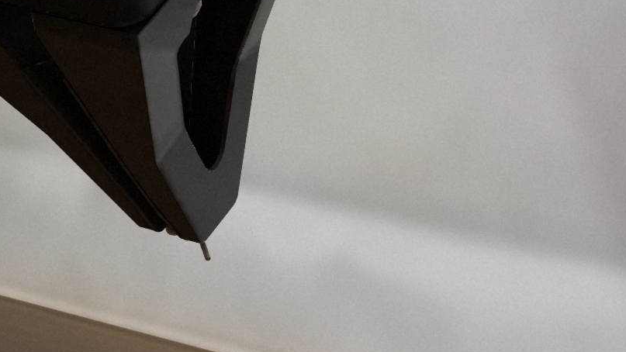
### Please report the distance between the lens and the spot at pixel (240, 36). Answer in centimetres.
46.6cm

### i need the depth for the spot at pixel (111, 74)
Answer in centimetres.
42.3cm

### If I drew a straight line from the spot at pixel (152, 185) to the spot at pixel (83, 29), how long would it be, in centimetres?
5.4cm

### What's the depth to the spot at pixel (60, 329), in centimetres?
63.4cm

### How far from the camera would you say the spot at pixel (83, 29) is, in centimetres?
41.5cm

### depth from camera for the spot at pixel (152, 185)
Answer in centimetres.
46.2cm

